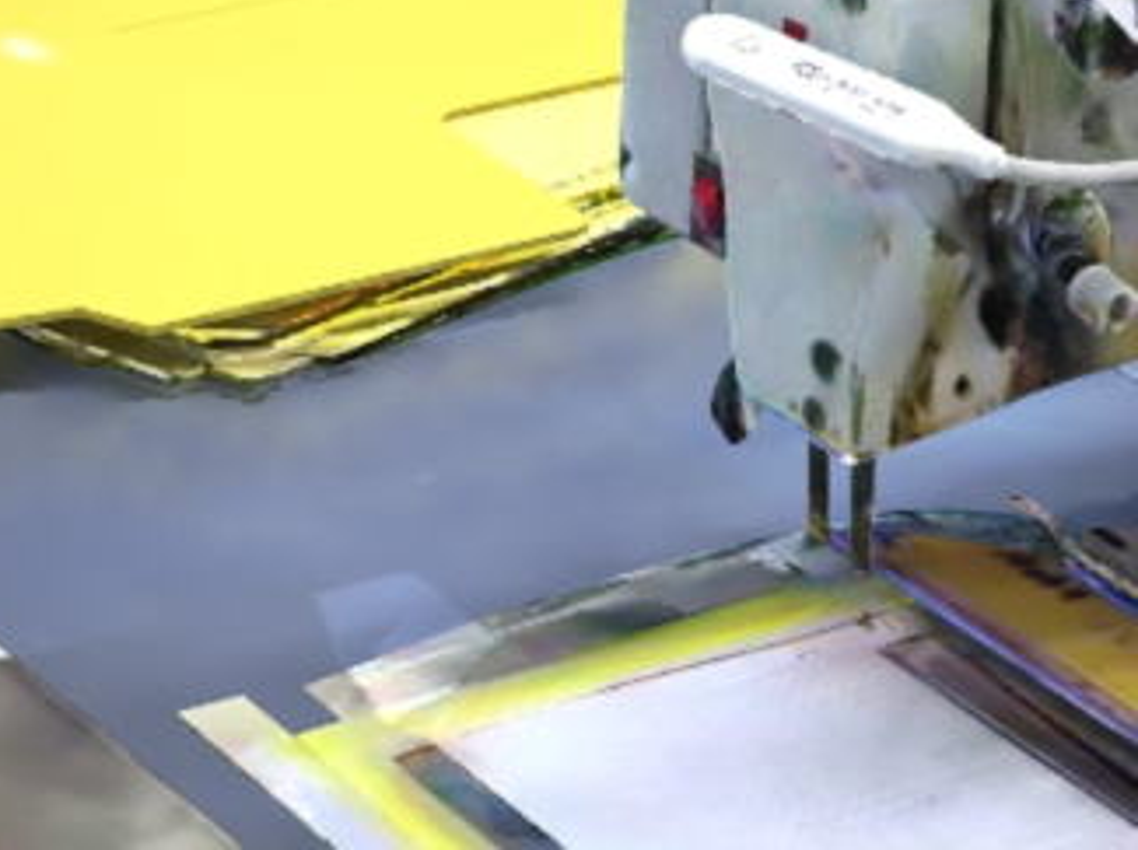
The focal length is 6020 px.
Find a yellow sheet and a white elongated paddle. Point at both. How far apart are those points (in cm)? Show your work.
Yellow sheet: pixel (64, 43), depth ~ 264.4 cm
White elongated paddle: pixel (961, 152), depth ~ 200.8 cm
Difference across the image ~ 32.5 cm
Depth difference = 264.4 - 200.8 = 63.6 cm
Distance = sqrt(difference across the image**2 + depth difference**2) = sqrt(32.5**2 + 63.6**2) = 71.4 cm
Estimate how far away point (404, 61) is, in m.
2.63
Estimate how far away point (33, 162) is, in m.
2.52
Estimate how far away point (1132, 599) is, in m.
2.16
